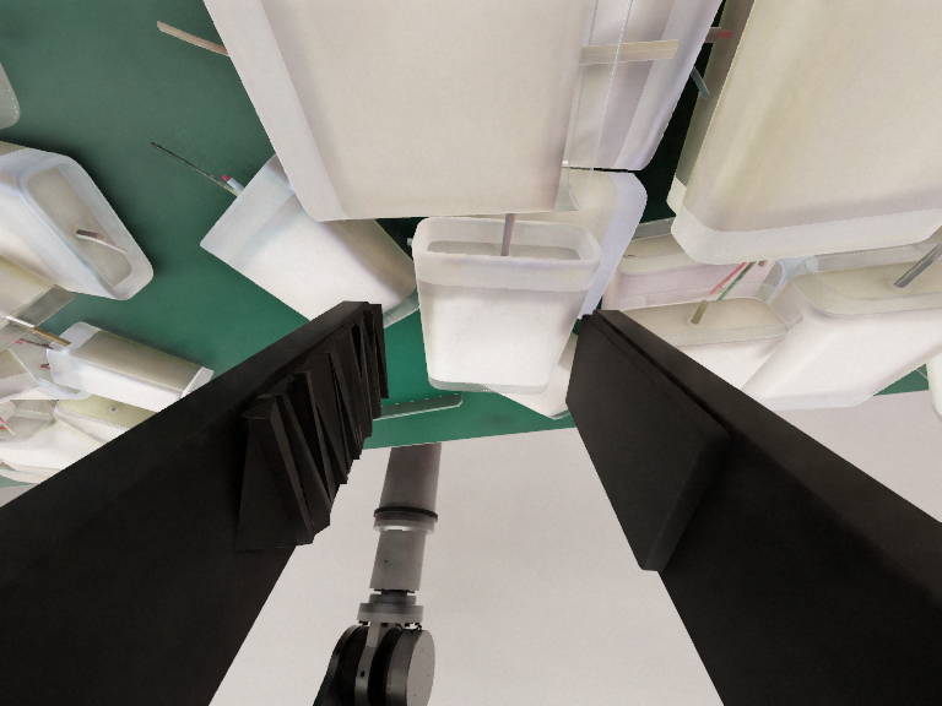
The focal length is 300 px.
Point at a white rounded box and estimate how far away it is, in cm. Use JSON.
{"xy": [493, 277], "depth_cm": 6.4}
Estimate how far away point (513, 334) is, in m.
0.08
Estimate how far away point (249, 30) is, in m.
0.04
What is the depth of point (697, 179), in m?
0.06
